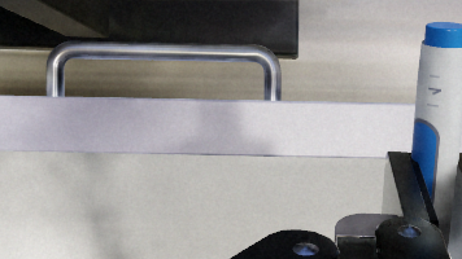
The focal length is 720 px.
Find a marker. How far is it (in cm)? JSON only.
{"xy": [439, 153], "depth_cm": 15.4}
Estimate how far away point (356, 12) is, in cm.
102.9
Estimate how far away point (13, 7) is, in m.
0.738
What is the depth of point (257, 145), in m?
0.241
